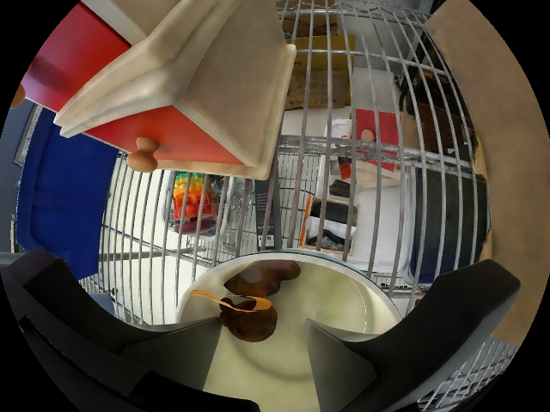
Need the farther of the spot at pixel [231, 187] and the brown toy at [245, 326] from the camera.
The spot at pixel [231, 187] is the more distant one.
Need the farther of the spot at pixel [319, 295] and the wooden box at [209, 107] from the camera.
The spot at pixel [319, 295] is the more distant one.
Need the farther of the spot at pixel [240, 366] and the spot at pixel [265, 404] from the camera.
The spot at pixel [240, 366] is the more distant one.
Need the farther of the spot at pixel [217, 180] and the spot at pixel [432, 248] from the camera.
The spot at pixel [217, 180] is the more distant one.
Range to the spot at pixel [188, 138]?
Roughly 3.9in from the viewpoint.
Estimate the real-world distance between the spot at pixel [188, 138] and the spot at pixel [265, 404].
About 7.3in, straight-line.
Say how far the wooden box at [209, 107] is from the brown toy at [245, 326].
My estimate is 4.9in.
